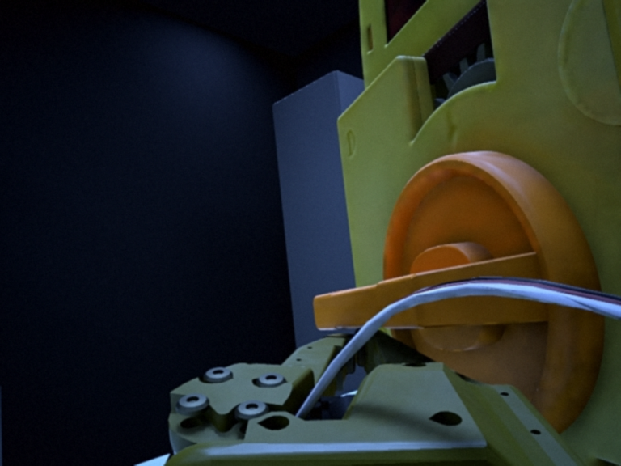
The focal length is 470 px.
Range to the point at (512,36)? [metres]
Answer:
0.133 m
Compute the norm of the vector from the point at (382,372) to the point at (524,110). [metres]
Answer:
0.088 m
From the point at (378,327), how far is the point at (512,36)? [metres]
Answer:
0.104 m
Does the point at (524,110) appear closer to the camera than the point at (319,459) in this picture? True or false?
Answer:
false
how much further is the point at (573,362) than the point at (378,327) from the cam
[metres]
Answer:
0.039 m
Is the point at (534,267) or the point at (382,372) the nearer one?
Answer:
the point at (382,372)
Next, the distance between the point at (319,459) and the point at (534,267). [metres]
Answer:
0.076 m
